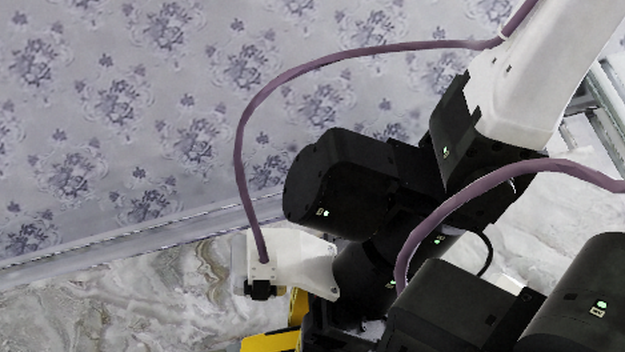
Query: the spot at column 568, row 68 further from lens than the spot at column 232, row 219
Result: Nope
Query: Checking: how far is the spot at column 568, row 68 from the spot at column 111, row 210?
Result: 0.56 m
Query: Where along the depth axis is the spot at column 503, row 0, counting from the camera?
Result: 1.37 m
